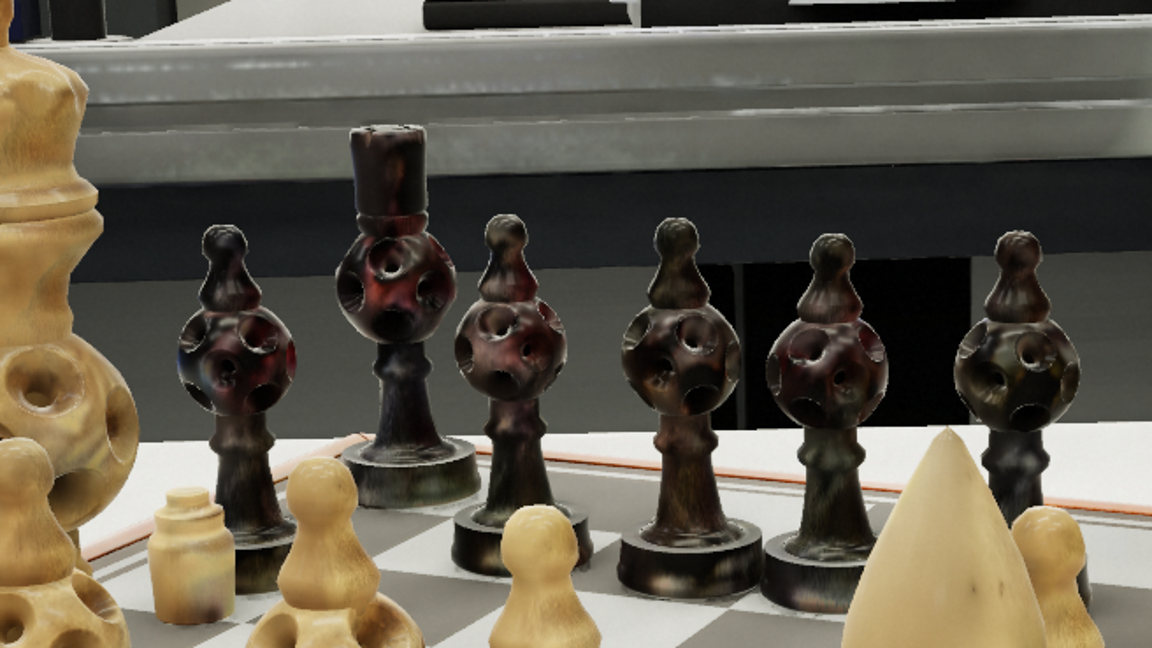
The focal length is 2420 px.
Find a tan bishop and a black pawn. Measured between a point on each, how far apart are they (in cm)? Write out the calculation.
Tan bishop: at (922, 608), depth ≈ 17.8 cm
Black pawn: at (1040, 376), depth ≈ 41.4 cm
Offset across the image ≈ 5.2 cm
Depth offset = 41.4 - 17.8 = 23.6 cm
Straight-line distance = sqrt(offset across the image^2 + depth offset^2) = sqrt(5.2^2 + 23.6^2) = 24.2 cm
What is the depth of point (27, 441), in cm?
27.7
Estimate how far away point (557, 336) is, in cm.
45.3
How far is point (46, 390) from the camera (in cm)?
34.8
